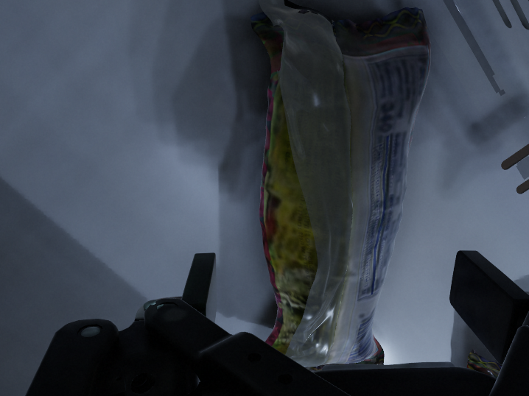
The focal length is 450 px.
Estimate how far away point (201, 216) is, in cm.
20.4
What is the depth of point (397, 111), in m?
0.16
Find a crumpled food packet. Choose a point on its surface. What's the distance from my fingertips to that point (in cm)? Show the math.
Where the fingertips would meet: pixel (329, 262), depth ≈ 17.5 cm
Crumpled food packet: pixel (340, 79), depth ≈ 14.9 cm
Ahead = object depth − fingertip depth = 14.9 − 17.5 = -2.6 cm
Right of the fingertips ≈ 0.1 cm
Down from the fingertips ≈ -6.3 cm
Distance = √(ahead² + right² + down²) = √((-2.6)² + 0.1² + (-6.3)²) = 6.8 cm
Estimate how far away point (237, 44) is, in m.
0.17
